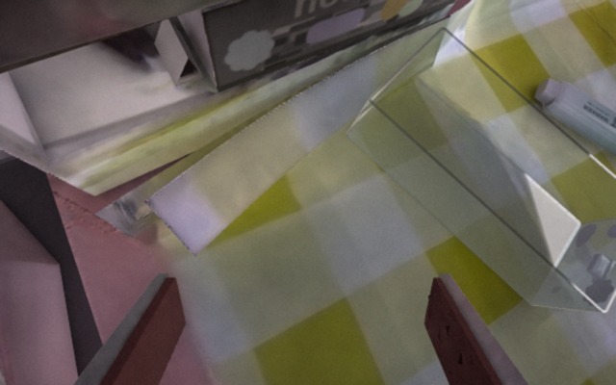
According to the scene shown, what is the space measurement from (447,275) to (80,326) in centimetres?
29.4

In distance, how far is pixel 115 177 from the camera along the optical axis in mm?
158

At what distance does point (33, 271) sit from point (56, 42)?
0.233 m

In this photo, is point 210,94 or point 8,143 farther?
point 210,94

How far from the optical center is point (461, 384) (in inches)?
3.31

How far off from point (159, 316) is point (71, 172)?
8.5 cm

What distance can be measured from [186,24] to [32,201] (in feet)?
0.830

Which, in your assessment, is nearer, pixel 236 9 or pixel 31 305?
pixel 236 9

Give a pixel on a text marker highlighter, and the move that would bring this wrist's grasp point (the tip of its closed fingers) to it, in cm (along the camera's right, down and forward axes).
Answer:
[558,106], offset (17.5, -9.7, 10.9)

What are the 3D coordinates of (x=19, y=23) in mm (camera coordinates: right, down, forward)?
(-62, -37, 68)

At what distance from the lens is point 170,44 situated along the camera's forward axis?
5.25 inches

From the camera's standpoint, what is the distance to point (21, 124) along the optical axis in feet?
0.382

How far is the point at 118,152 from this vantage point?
14.0 centimetres

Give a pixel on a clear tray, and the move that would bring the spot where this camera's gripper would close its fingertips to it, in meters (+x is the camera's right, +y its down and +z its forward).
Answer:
(480,168), offset (0.115, -0.053, 0.098)

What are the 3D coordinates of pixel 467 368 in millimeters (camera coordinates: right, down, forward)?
(41, 45, 81)

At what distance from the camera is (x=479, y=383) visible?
2.96 inches

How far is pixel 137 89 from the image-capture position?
0.446 feet

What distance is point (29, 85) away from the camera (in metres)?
0.129

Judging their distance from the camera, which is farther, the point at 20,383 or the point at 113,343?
the point at 20,383
